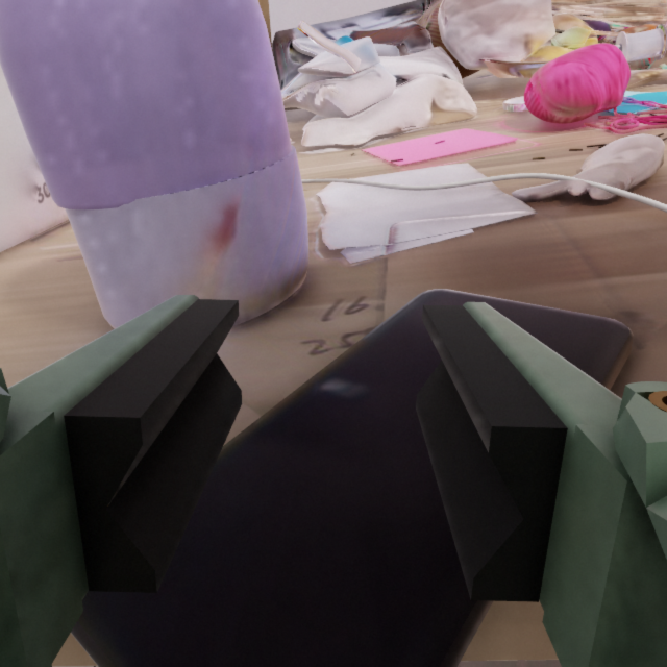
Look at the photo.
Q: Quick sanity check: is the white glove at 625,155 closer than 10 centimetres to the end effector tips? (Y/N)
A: N
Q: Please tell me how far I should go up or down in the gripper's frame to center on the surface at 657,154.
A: The gripper's vertical error to the surface at 657,154, expressed in its own frame, is 4.3 centimetres up.
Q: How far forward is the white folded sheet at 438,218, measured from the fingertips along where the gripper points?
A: About 21.9 centimetres.
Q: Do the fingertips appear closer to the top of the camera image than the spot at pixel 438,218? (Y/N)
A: N.
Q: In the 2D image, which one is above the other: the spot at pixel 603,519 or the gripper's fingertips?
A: The gripper's fingertips appear above the spot at pixel 603,519 in the 2D image.
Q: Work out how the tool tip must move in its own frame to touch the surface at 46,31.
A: 9.3 centimetres to the left, 7.7 centimetres up and 9.4 centimetres forward in the hand's frame.
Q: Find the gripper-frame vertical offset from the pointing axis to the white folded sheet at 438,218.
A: It's 0.7 centimetres up.
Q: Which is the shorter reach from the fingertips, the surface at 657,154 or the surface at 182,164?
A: Closer one's the surface at 182,164.
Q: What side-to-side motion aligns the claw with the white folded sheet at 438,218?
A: About 5.6 centimetres to the right, I think.
